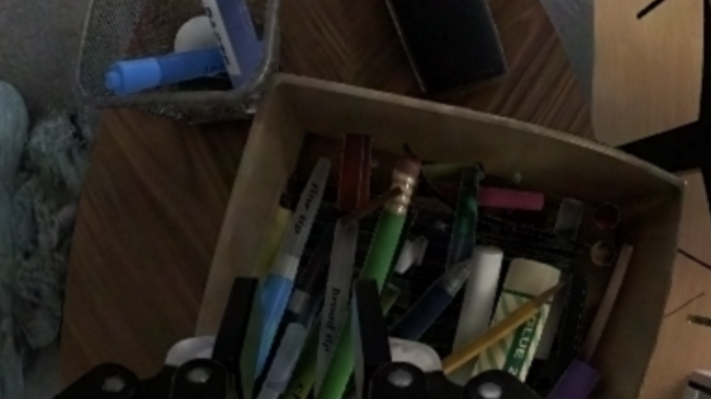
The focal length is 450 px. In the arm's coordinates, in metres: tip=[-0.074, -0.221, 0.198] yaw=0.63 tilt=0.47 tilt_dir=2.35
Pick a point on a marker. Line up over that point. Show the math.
Marker: at (286, 258)
Spot straight below the gripper: (329, 266)
Error right in the picture: about -0.019 m
Error up in the picture: about 0.006 m
Picture right, in the arm's axes = (cos(yaw), sin(yaw)) = (cos(0.63), sin(0.63)) = (0.808, 0.589)
Picture up, in the arm's axes = (-sin(yaw), cos(yaw)) = (-0.589, 0.808)
Move = error right * picture right + error up * picture up = -0.019 * (0.808, 0.589) + 0.006 * (-0.589, 0.808) = (-0.019, -0.006) m
Target = tip + move = (-0.074, -0.221) + (-0.019, -0.006) = (-0.093, -0.227) m
Length of the move = sqrt((-0.019)^2 + (-0.006)^2) = 0.01992 m
Lined up before moving (within 0.02 m)? 0.01992 < 0.02, so yes
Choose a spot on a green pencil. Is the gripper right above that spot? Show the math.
Green pencil: at (336, 379)
Spot straight below the gripper: (329, 266)
Error right in the picture: about 0.006 m
Error up in the picture: about -0.051 m
Picture right, in the arm's axes = (cos(yaw), sin(yaw)) = (cos(0.63), sin(0.63)) = (0.808, 0.589)
Picture up, in the arm's axes = (-sin(yaw), cos(yaw)) = (-0.589, 0.808)
Move = error right * picture right + error up * picture up = 0.006 * (0.808, 0.589) + (-0.051) * (-0.589, 0.808) = (0.035, -0.038) m
Target = tip + move = (-0.074, -0.221) + (0.035, -0.038) = (-0.039, -0.259) m
Length of the move = sqrt(0.035^2 + (-0.038)^2) = 0.052 m
Lined up (within 0.02 m)? 0.052 >= 0.02, so no
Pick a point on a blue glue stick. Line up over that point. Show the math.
Blue glue stick: at (225, 23)
Spot straight below the gripper: (329, 266)
Error right in the picture: about -0.051 m
Error up in the picture: about 0.127 m
Picture right, in the arm's axes = (cos(yaw), sin(yaw)) = (cos(0.63), sin(0.63)) = (0.808, 0.589)
Picture up, in the arm's axes = (-sin(yaw), cos(yaw)) = (-0.589, 0.808)
Move = error right * picture right + error up * picture up = -0.051 * (0.808, 0.589) + 0.127 * (-0.589, 0.808) = (-0.116, 0.073) m
Target = tip + move = (-0.074, -0.221) + (-0.116, 0.073) = (-0.190, -0.148) m
Length of the move = sqrt((-0.116)^2 + 0.073^2) = 0.137 m
Lined up before moving (within 0.02 m)? 0.137 >= 0.02, so no
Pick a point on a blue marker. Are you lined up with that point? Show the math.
Blue marker: at (206, 62)
Spot straight below the gripper: (329, 266)
Error right in the picture: about -0.067 m
Error up in the picture: about 0.112 m
Picture right, in the arm's axes = (cos(yaw), sin(yaw)) = (cos(0.63), sin(0.63)) = (0.808, 0.589)
Picture up, in the arm's axes = (-sin(yaw), cos(yaw)) = (-0.589, 0.808)
Move = error right * picture right + error up * picture up = -0.067 * (0.808, 0.589) + 0.112 * (-0.589, 0.808) = (-0.120, 0.051) m
Target = tip + move = (-0.074, -0.221) + (-0.120, 0.051) = (-0.194, -0.170) m
Length of the move = sqrt((-0.120)^2 + 0.051^2) = 0.130 m
Lined up (within 0.02 m)? 0.130 >= 0.02, so no
